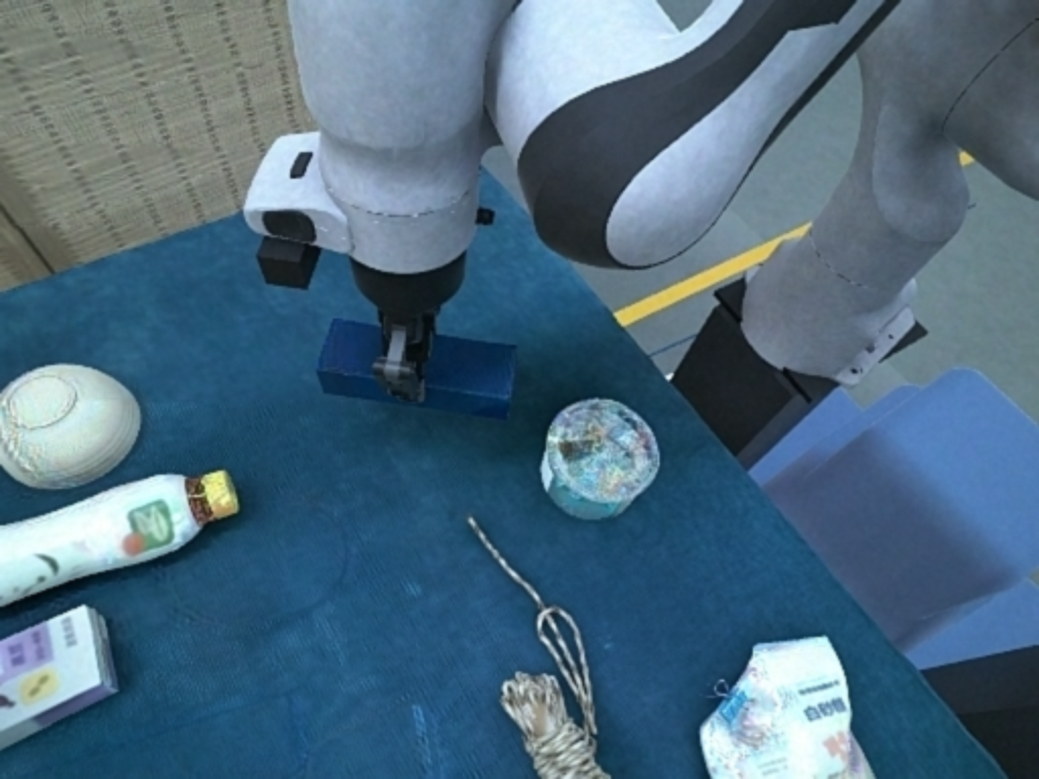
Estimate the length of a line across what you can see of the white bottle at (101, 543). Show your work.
Real span ≈ 5.9 cm
Edge pixels: (88, 499), (110, 569)
Apparent span = sqrt((110 - 88)^2 + (569 - 499)^2) = 73 px
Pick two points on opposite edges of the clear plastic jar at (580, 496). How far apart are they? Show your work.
Real span ≈ 8.0 cm
Edge pixels: (541, 476), (618, 515)
Apparent span = sqrt((618 - 541)^2 + (515 - 476)^2) = 86 px
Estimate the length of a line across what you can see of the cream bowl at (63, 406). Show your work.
Real span ≈ 10.7 cm
Edge pixels: (70, 365), (70, 486)
Apparent span = 486 - 365 = 121 px
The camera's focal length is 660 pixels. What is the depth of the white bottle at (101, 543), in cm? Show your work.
Distance from the camera = focal length * real span / apparent span = 660 * 5.9 / 73 = 53.3 cm
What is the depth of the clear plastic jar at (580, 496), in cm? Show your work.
Distance from the camera = focal length * real span / apparent span = 660 * 8.0 / 86 = 61.4 cm
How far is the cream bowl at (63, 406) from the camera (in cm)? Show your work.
Distance from the camera = focal length * real span / apparent span = 660 * 10.7 / 121 = 58.4 cm
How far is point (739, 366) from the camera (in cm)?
79.7
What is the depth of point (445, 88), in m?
0.291
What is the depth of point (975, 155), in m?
0.510
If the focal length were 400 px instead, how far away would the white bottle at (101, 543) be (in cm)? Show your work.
Distance from the camera = focal length * real span / apparent span = 400 * 5.9 / 73 = 32.3 cm
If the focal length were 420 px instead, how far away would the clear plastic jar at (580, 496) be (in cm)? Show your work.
Distance from the camera = focal length * real span / apparent span = 420 * 8.0 / 86 = 39.1 cm
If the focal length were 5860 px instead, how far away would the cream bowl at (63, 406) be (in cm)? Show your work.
Distance from the camera = focal length * real span / apparent span = 5860 * 10.7 / 121 = 518.2 cm
